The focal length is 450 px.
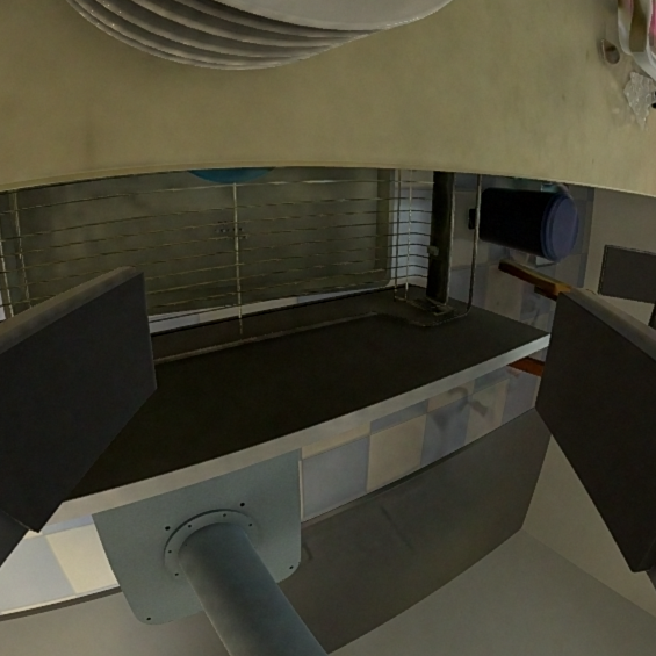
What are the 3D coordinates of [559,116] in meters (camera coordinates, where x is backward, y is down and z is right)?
(-0.413, -0.234, 0.256)

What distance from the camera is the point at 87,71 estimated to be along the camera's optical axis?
7.35 inches

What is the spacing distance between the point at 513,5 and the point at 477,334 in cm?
45.7

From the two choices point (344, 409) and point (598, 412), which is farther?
point (344, 409)

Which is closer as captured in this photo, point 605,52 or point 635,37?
point 635,37

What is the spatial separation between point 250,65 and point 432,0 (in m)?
0.088

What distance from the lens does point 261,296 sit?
703mm

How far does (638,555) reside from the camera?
48 millimetres

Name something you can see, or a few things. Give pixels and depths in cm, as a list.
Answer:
- pedal bin (549, 232): 139.6 cm

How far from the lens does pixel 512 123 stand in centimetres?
37.3

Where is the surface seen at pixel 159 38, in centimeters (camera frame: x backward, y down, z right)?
(-15.1, -12.0, -7.0)

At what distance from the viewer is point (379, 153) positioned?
30.2 centimetres

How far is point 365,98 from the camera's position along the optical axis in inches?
11.13

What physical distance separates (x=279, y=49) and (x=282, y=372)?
411 millimetres

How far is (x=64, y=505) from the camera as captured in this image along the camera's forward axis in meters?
0.301

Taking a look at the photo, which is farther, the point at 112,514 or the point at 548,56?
the point at 112,514

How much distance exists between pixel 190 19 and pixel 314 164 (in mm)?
158

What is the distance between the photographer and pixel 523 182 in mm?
1688
